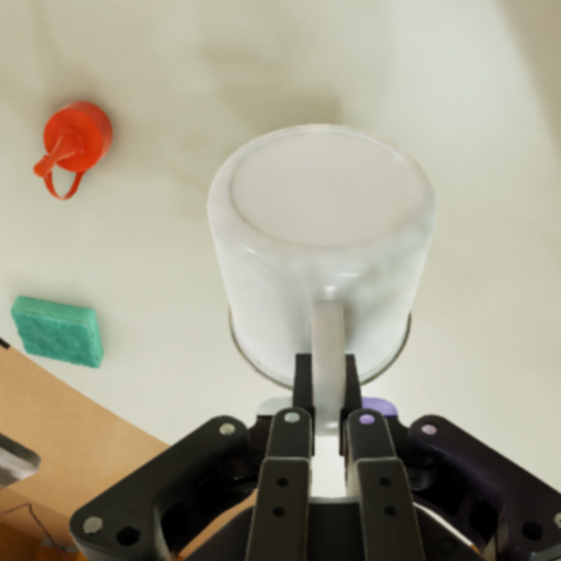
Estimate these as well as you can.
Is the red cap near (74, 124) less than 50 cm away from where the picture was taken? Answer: yes
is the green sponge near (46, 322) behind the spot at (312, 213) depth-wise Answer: yes
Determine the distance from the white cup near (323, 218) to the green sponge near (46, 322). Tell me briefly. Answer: Around 28.7 cm, point to point.
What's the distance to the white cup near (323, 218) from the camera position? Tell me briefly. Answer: The depth is 14.0 cm.
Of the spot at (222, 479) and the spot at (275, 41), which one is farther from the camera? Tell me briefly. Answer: I'd go with the spot at (275, 41).
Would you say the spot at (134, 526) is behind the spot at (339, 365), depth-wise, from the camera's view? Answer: no
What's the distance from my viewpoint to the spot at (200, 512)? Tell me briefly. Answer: I'd say 11.1 cm.
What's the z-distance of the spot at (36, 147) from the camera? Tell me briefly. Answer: I'd say 24.0 cm.
